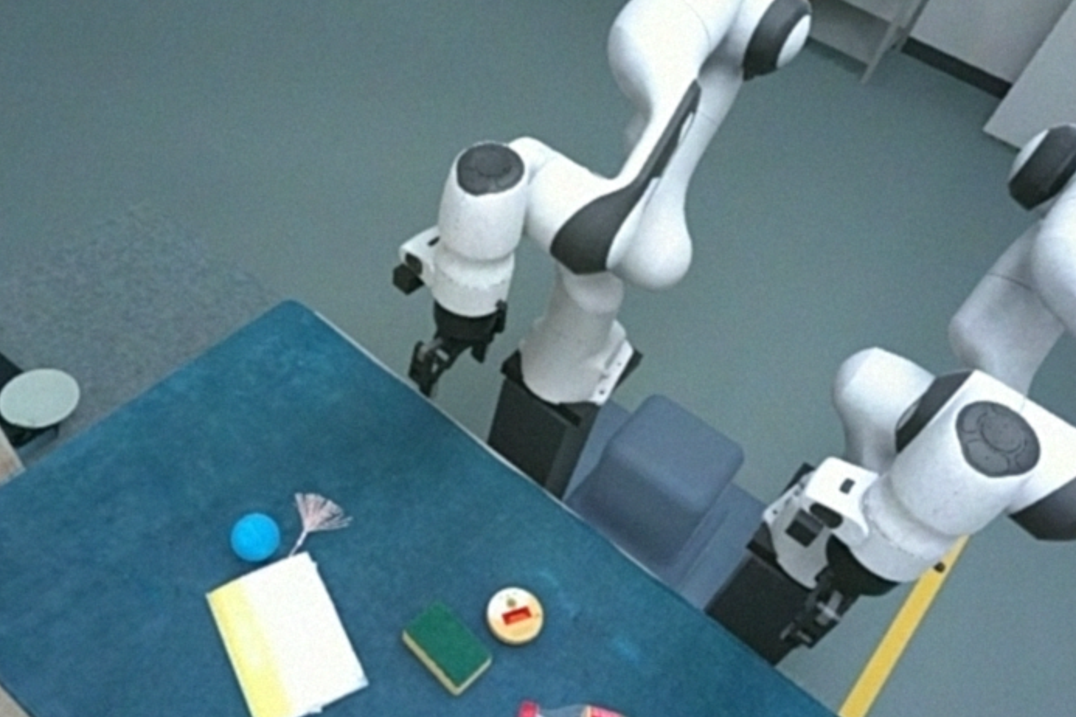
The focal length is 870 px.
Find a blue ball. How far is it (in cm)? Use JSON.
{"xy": [260, 542], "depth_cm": 118.8}
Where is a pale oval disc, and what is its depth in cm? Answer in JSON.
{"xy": [61, 393], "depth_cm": 217.3}
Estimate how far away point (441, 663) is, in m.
1.145
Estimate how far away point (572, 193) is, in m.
0.904
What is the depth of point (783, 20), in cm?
104.0
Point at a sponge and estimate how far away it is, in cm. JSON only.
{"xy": [429, 643], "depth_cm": 116.0}
